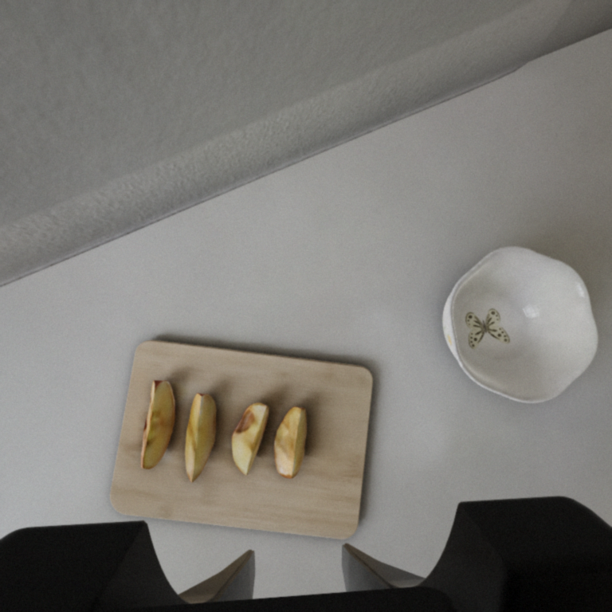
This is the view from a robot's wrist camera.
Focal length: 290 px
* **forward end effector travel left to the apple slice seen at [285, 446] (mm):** 119
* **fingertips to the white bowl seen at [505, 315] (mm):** 270
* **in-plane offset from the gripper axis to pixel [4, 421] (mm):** left: 266 / down: 22
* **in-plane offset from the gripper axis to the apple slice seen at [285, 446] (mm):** left: 7 / down: 34
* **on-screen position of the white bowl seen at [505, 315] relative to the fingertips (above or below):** above
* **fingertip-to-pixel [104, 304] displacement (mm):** left: 180 / up: 83 / forward: 179
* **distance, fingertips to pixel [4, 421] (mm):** 307
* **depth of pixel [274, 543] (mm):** 263
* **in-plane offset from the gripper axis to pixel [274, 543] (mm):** left: 19 / down: 129
